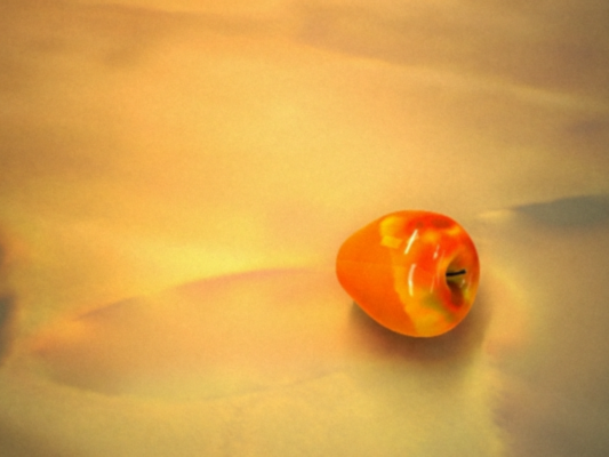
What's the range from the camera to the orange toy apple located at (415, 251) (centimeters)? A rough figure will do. 52
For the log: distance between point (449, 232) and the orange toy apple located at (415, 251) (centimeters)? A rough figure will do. 3
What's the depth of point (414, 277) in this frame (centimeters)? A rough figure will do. 52
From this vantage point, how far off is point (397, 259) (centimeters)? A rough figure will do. 52
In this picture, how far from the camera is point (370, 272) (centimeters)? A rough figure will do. 53
